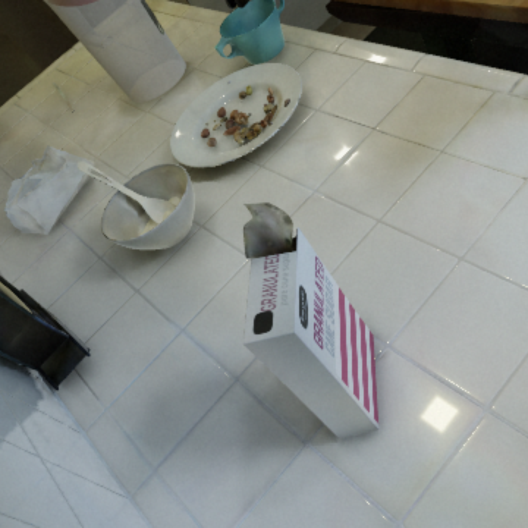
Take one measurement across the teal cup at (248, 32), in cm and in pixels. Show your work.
Actual size: about 10.0 cm
Edges: (220, 32), (283, 32)
Apparent size = 283 - 220 = 63 px
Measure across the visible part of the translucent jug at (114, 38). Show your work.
Actual size: about 11.8 cm
Edges: (93, 57), (149, 8)
Apparent size = sqrt((149 - 93)^2 + (57 - 8)^2) = 74 px
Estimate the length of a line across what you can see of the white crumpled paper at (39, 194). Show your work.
Actual size: about 13.8 cm
Edges: (16, 227), (70, 154)
Apparent size = sqrt((70 - 16)^2 + (227 - 154)^2) = 91 px
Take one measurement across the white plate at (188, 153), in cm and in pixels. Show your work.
Actual size: about 21.1 cm
Edges: (173, 156), (298, 73)
Apparent size = sqrt((298 - 173)^2 + (156 - 73)^2) = 150 px
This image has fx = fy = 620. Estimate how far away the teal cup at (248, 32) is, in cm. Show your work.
Depth = focal length * actual size / apparent size = 620 * 10.0 / 63 = 98.4 cm
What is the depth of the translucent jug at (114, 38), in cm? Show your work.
Depth = focal length * actual size / apparent size = 620 * 11.8 / 74 = 98.9 cm
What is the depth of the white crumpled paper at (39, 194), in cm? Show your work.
Depth = focal length * actual size / apparent size = 620 * 13.8 / 91 = 94.0 cm
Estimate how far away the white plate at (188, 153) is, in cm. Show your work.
Depth = focal length * actual size / apparent size = 620 * 21.1 / 150 = 87.2 cm
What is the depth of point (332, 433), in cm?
53.8
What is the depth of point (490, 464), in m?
0.471
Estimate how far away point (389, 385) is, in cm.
54.5
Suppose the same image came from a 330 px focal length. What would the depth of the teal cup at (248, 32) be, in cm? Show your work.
Depth = focal length * actual size / apparent size = 330 * 10.0 / 63 = 52.4 cm
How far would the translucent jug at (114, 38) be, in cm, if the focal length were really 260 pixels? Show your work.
Depth = focal length * actual size / apparent size = 260 * 11.8 / 74 = 41.5 cm
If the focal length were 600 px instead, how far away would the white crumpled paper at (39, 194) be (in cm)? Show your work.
Depth = focal length * actual size / apparent size = 600 * 13.8 / 91 = 91.0 cm
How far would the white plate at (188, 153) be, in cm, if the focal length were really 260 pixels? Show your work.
Depth = focal length * actual size / apparent size = 260 * 21.1 / 150 = 36.6 cm
